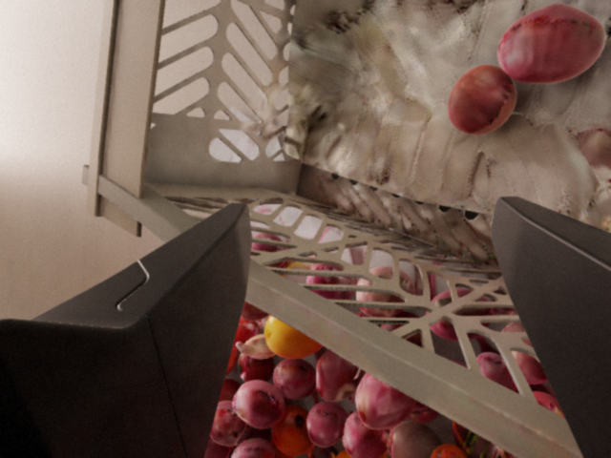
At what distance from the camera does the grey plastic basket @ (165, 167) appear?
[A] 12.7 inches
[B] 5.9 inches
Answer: [A] 12.7 inches
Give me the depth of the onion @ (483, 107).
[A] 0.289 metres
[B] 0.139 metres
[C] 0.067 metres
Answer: [A] 0.289 metres
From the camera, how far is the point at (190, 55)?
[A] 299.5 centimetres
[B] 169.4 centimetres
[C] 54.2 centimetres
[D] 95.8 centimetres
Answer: [C] 54.2 centimetres
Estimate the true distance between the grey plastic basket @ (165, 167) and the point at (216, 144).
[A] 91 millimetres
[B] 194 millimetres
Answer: [B] 194 millimetres
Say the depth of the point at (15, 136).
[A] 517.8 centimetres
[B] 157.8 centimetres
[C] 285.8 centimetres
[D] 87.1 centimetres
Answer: [D] 87.1 centimetres
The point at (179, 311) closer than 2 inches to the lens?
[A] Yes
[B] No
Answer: [B] No
